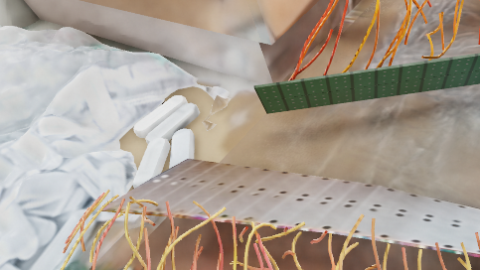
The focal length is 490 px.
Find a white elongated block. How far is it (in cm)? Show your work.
Pixel: (158, 132)
Edges: (157, 137), (196, 106)
Apparent size = √((196 - 157)² + (137 - 106)²) = 50 px
Physical size ≈ 4.7 cm
Distance from the camera = focal length × physical size / apparent size = 490 × 4.7 / 50 = 46.1 cm
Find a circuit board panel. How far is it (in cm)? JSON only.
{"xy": [361, 91], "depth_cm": 38.2}
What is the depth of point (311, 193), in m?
0.322
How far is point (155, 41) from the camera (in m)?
0.552
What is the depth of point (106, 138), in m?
0.455
